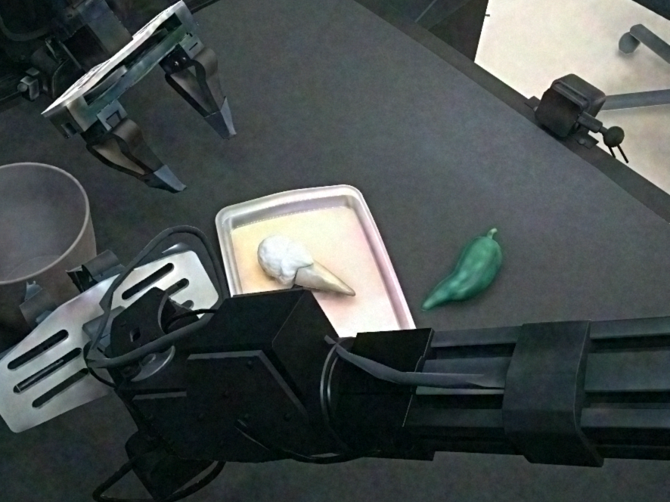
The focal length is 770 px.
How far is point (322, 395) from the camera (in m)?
0.290
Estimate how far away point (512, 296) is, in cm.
69.5
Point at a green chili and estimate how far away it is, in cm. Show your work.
Pixel: (469, 278)
Opposite edges: (456, 267), (484, 289)
Span in the image = sqrt((484 - 456)^2 + (289 - 267)^2) = 36 px
Physical span ≈ 3.2 cm
Depth = focal length * physical span / span in the image = 770 * 3.2 / 36 = 68.4 cm
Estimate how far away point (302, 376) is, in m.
0.294
